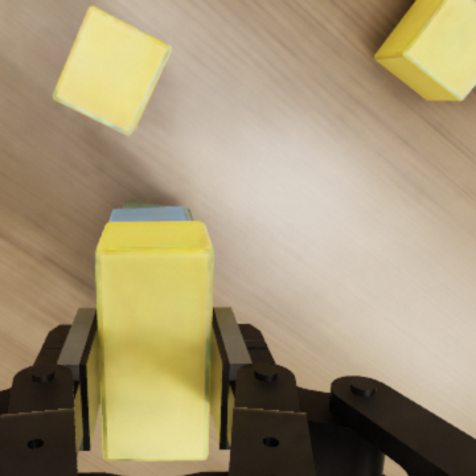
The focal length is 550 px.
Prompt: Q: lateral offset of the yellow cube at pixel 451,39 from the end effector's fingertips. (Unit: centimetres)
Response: right: 10.8

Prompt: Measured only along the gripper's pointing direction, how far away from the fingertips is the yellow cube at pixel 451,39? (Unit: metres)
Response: 0.076

